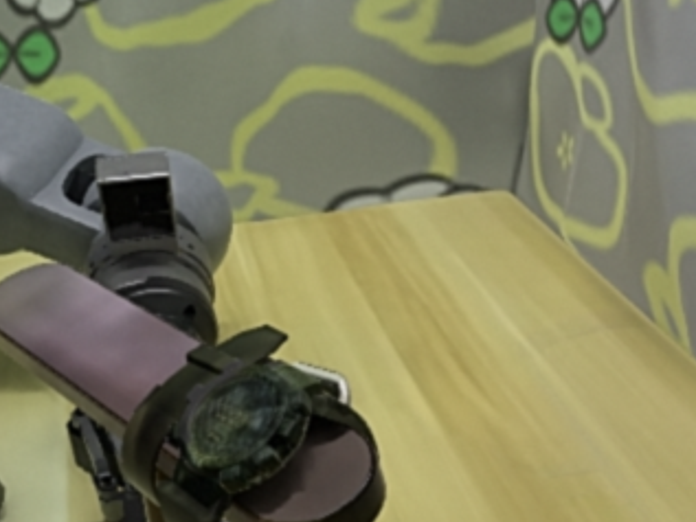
> Depth to point (514, 391), please.
It's roughly 68.7 cm from the lens.
> Which of point (249, 406) and point (598, 319) is the camera farther from?
Point (598, 319) lies farther out.
> In this picture, how far from the camera is point (607, 463)?
Roughly 60.9 cm.
> Distance, point (86, 207) to point (598, 319)?
Just about 35.6 cm.
> Let me know the depth of point (31, 437).
The camera is 66.8 cm from point (31, 437).
> how far away is point (249, 406) from point (607, 463)
approx 31.3 cm
